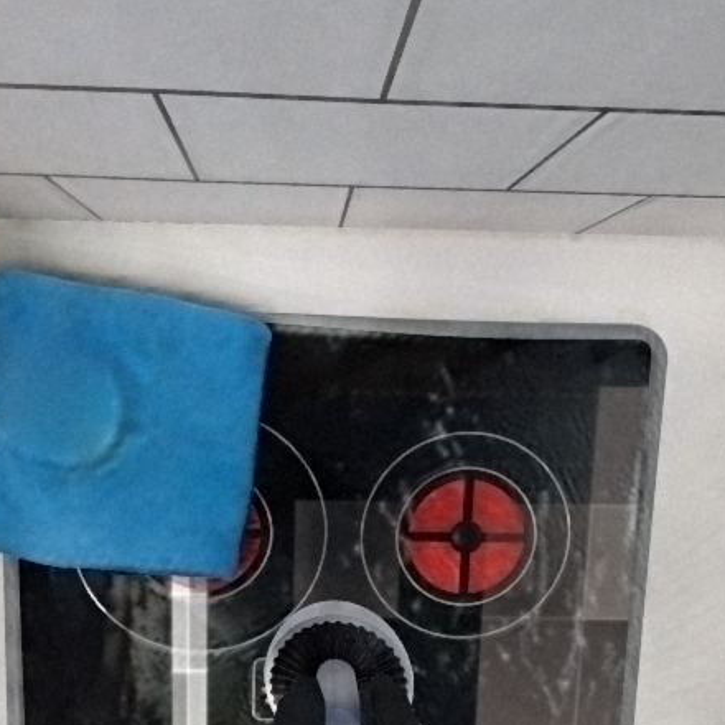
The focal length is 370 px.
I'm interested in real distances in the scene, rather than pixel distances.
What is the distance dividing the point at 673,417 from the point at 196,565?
21.4 cm

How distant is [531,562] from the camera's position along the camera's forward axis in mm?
169

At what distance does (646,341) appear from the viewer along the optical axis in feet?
0.594

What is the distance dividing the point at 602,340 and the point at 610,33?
12.3 centimetres

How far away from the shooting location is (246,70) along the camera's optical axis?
0.074 m

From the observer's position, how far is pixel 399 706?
0.083 metres

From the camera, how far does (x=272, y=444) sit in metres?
0.145

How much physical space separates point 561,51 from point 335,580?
0.173m

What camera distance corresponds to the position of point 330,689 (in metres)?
0.089

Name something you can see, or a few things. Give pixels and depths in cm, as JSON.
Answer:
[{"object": "blue cloth", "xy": [70, 368], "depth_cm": 12.2}]

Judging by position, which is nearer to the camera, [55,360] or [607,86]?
[607,86]

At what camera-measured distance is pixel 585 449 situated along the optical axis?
0.573 ft

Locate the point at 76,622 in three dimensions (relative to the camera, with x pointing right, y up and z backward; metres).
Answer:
(-0.125, -0.113, -0.124)

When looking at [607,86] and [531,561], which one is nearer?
[607,86]

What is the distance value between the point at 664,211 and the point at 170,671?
266 mm

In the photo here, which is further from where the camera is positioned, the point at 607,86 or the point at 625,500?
the point at 625,500

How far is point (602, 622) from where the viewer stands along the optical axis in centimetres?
17.5

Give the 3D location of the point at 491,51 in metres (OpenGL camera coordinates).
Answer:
(0.020, 0.055, -0.079)
